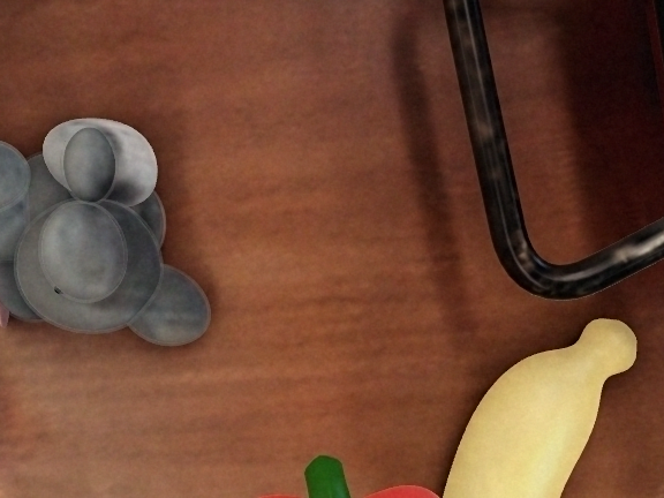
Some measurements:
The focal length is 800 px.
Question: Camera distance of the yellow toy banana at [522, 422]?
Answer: 197 mm.

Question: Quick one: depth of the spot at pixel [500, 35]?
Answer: 221 mm.

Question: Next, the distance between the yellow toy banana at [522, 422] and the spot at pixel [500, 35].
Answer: 104 mm.

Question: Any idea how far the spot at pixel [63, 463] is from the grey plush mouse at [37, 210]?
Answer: 73 mm.

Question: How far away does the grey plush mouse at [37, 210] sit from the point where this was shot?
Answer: 191 mm.

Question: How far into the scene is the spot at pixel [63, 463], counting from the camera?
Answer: 218 mm.

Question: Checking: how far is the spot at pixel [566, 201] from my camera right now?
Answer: 222 mm.

